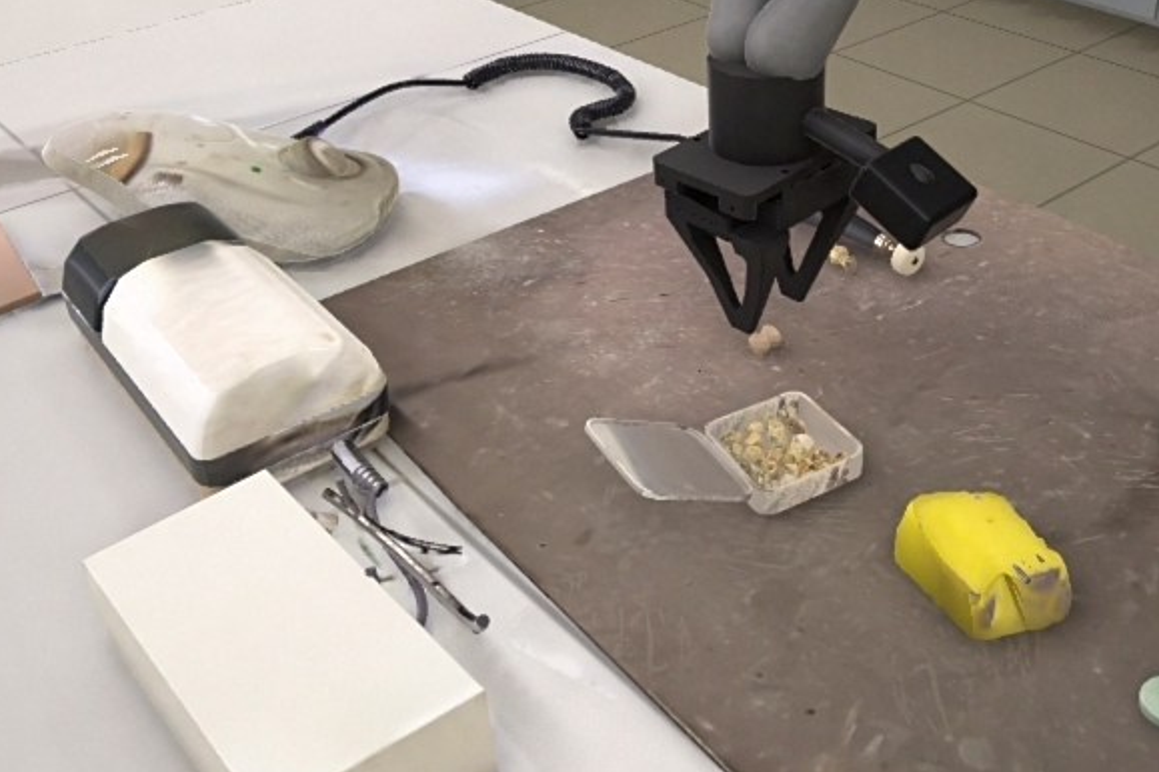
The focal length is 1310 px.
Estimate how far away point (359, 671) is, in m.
0.463
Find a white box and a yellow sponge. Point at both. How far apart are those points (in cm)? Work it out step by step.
White box: pixel (291, 751), depth ≈ 43.4 cm
Yellow sponge: pixel (967, 543), depth ≈ 53.6 cm
Gap across the image ≈ 25.2 cm
Depth gap = 53.6 - 43.4 = 10.2 cm
Straight-line distance = √(gap across the image² + depth gap²) = √(25.2² + 10.2²) = 27.2 cm
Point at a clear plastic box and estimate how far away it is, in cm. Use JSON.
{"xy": [643, 445], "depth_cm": 59.1}
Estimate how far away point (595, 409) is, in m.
0.664
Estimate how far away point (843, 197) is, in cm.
65.6
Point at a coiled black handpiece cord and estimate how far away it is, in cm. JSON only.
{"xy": [489, 73], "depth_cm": 104.1}
